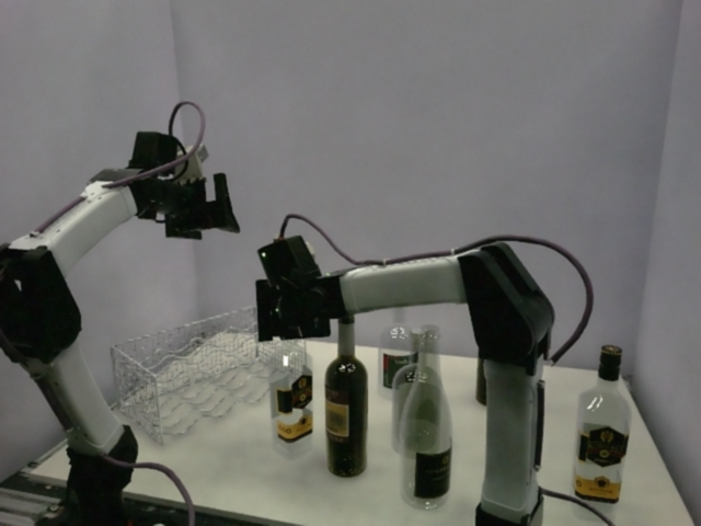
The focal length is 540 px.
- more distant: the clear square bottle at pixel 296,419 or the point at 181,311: The point at 181,311.
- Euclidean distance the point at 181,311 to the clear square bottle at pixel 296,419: 69 centimetres.
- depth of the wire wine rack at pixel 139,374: 106 centimetres.
